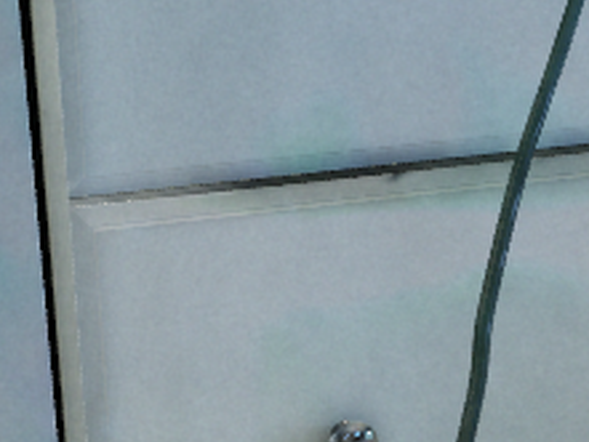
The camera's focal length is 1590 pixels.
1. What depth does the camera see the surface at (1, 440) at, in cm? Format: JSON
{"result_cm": 82.6}
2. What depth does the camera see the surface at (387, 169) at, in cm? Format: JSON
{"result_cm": 92.4}
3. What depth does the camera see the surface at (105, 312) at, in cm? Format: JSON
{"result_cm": 88.7}
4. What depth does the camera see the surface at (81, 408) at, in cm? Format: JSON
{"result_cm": 85.0}
